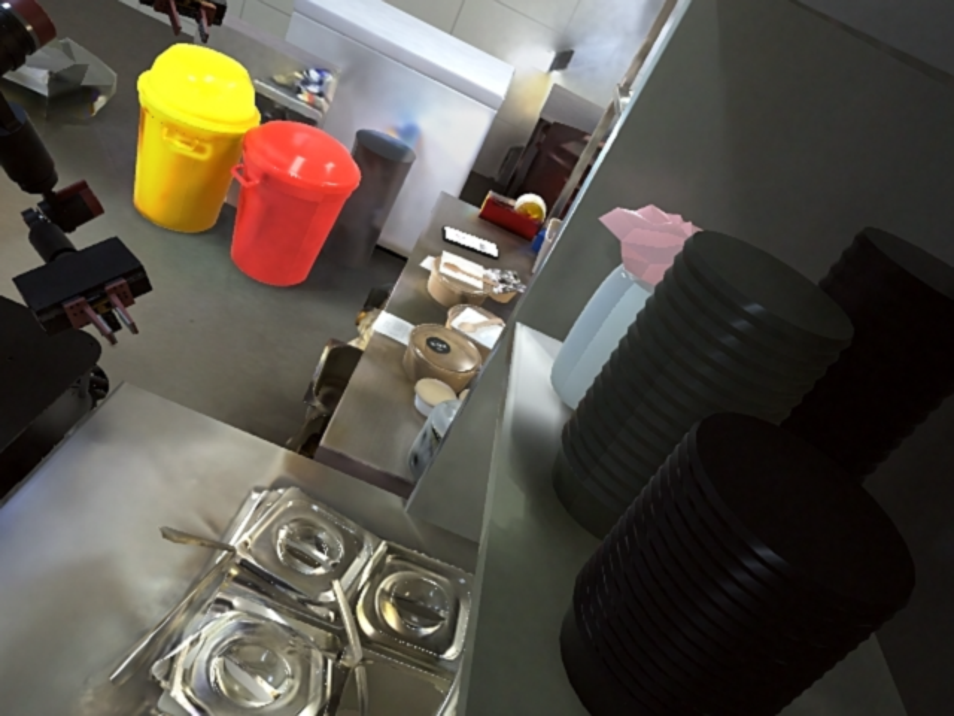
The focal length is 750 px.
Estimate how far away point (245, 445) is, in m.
1.099
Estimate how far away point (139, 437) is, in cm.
103.0
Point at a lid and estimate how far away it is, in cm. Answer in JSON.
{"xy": [245, 663], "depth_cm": 85.8}
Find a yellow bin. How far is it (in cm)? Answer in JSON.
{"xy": [178, 137], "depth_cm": 266.1}
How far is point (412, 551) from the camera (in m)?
1.061
